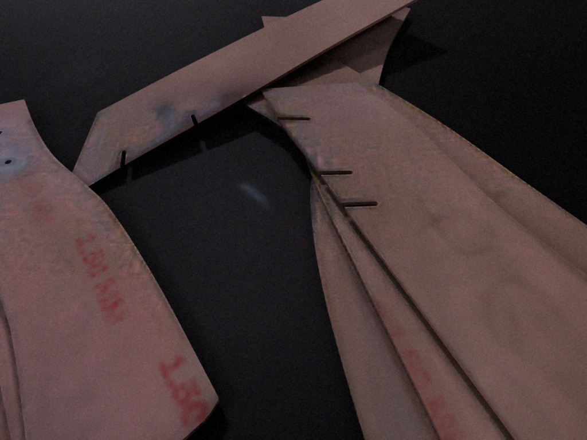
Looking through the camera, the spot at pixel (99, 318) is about 10.9 centimeters away.
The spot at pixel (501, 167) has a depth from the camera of 13.3 centimeters.
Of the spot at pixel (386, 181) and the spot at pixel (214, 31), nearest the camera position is the spot at pixel (386, 181).
